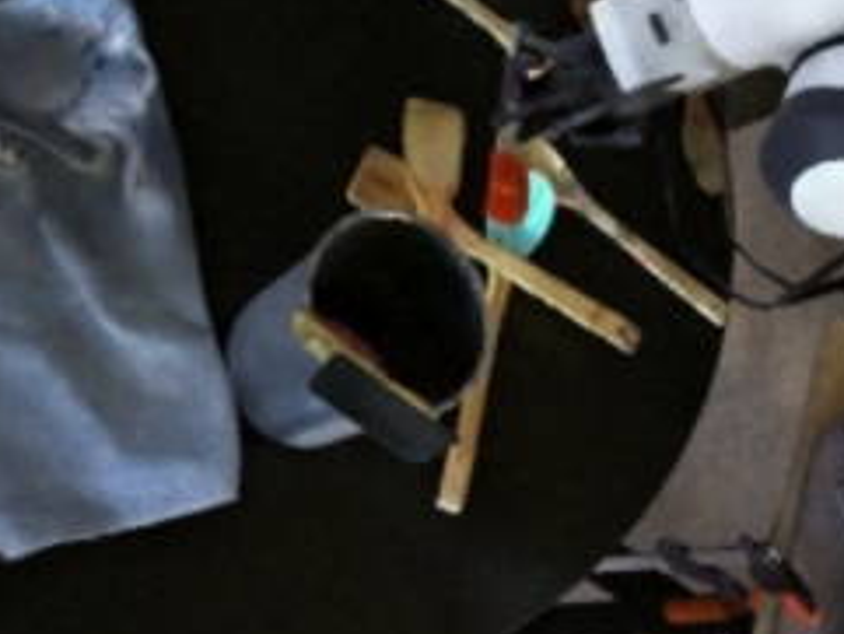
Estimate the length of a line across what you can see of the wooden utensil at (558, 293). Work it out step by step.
True span ≈ 20.9 cm
Opposite edges: (445, 220), (637, 345)
Span in pixels = √((637 - 445)² + (345 - 220)²) = 229 px
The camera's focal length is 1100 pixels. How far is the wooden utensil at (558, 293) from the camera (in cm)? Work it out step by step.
Depth = focal length · true span / span in pixels = 1100 · 20.9 / 229 = 100.4 cm
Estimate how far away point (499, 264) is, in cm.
96.3
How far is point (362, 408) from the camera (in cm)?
61.2
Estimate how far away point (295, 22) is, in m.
0.97
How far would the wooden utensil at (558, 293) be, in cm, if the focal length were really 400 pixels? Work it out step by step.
Depth = focal length · true span / span in pixels = 400 · 20.9 / 229 = 36.5 cm
